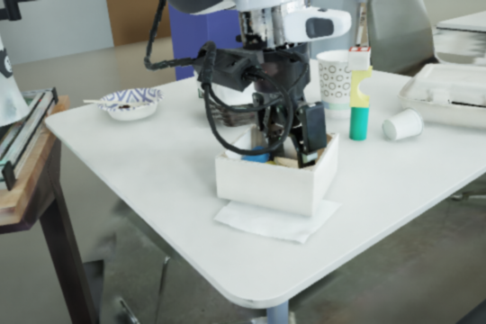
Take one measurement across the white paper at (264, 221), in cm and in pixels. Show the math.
True size ≈ 12.7 cm
Edges: (220, 221), (324, 221)
Apparent size = 324 - 220 = 104 px
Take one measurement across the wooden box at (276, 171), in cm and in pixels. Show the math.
True size ≈ 16.8 cm
Edges: (216, 168), (334, 175)
Apparent size = √((334 - 216)² + (175 - 168)²) = 118 px
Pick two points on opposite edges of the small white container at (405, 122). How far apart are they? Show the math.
True size ≈ 4.1 cm
Edges: (397, 114), (408, 136)
Apparent size = √((408 - 397)² + (136 - 114)²) = 25 px
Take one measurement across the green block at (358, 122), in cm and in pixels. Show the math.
True size ≈ 5.8 cm
Edges: (357, 140), (360, 107)
Apparent size = √((360 - 357)² + (140 - 107)²) = 33 px
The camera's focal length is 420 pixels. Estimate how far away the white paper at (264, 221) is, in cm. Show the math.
Distance = focal length × true size / apparent size = 420 × 12.7 / 104 = 51.3 cm
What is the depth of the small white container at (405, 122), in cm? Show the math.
Distance = focal length × true size / apparent size = 420 × 4.1 / 25 = 68.9 cm
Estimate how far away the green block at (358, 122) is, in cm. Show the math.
Distance = focal length × true size / apparent size = 420 × 5.8 / 33 = 73.8 cm
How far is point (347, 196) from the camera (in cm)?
55.7
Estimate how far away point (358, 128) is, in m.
0.69
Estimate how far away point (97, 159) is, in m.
0.73
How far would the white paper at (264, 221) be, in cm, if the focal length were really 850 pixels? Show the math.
Distance = focal length × true size / apparent size = 850 × 12.7 / 104 = 103.8 cm
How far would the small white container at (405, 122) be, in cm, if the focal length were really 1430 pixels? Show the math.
Distance = focal length × true size / apparent size = 1430 × 4.1 / 25 = 234.5 cm
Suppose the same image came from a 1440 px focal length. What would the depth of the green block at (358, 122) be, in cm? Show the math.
Distance = focal length × true size / apparent size = 1440 × 5.8 / 33 = 253.1 cm
